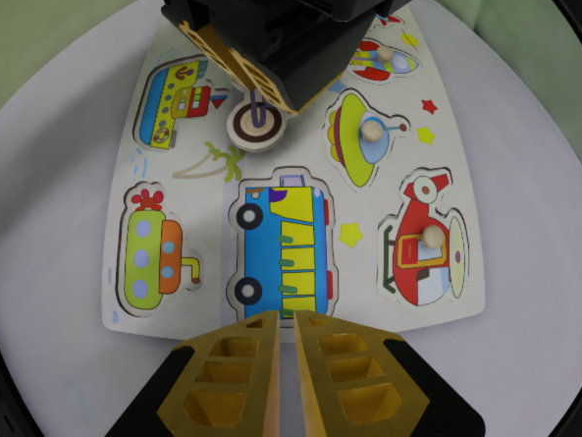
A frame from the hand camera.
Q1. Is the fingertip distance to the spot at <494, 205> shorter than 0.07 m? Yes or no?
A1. No.

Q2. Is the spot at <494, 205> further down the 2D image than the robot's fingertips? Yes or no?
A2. No.

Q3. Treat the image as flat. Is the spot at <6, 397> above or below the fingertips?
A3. Below.

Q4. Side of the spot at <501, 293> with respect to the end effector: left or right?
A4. Right.

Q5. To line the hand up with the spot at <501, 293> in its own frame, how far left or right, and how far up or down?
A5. Right 0.139 m; down 0.032 m.

